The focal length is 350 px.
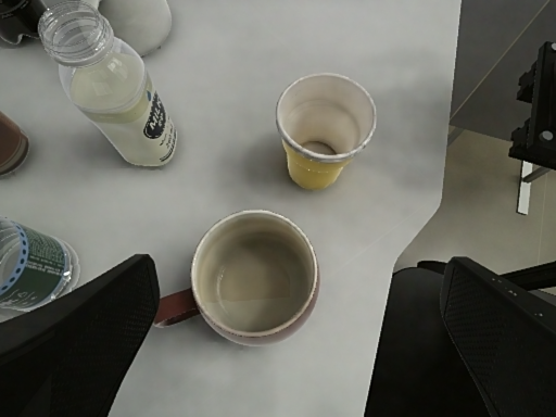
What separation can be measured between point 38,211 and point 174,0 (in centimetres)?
27.6

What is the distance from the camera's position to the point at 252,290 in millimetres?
291

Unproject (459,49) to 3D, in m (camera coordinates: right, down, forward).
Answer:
(0.386, -0.337, 0.740)

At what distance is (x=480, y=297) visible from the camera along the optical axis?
0.097m

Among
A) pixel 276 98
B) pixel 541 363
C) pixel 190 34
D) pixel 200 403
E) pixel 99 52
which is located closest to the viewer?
pixel 541 363

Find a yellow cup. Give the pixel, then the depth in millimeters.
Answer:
(333, 123), 304 millimeters

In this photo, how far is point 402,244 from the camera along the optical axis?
1.019 feet

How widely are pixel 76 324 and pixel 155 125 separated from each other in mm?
228

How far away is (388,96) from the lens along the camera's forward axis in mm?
363

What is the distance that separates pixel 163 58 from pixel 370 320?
336mm

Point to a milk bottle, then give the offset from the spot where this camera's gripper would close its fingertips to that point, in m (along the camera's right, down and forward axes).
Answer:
[130,122], offset (-0.115, -0.088, 0.134)

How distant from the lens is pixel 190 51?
1.245ft

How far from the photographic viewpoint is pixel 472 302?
0.101 m

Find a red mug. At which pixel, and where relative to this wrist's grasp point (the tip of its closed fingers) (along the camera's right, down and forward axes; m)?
[275, 275], offset (-0.009, 0.032, 0.171)

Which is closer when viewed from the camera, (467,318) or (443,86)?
(467,318)

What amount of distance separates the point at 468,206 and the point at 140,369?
1.120m

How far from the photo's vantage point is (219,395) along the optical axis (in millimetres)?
270

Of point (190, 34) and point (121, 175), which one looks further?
point (190, 34)

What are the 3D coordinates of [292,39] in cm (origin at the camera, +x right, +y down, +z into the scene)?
(1.6, -18.7, 38.6)

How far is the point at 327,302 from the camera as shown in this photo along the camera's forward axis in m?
0.294
